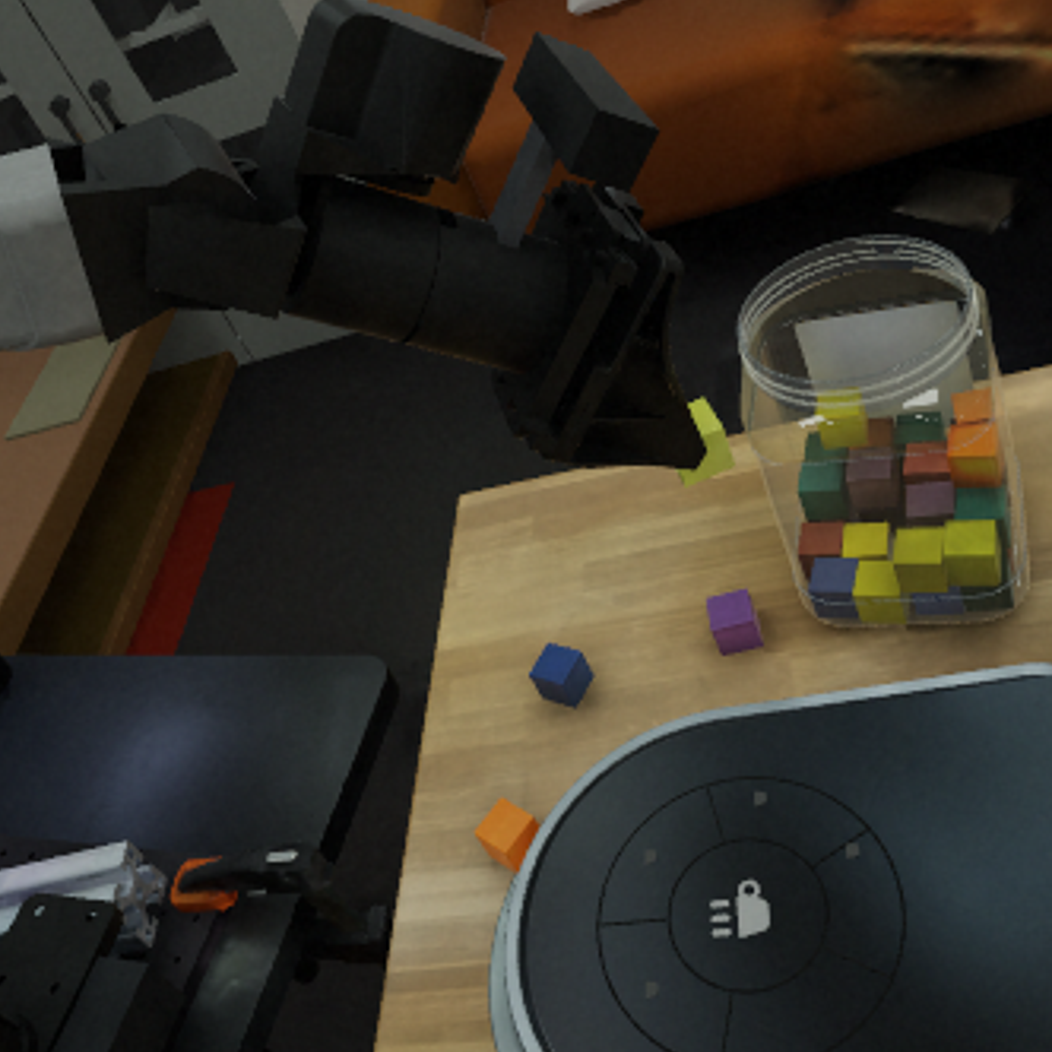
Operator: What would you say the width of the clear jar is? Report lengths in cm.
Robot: Roughly 13.1 centimeters.
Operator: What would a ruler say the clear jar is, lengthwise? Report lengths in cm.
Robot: I'd put the clear jar at 21.6 centimeters.
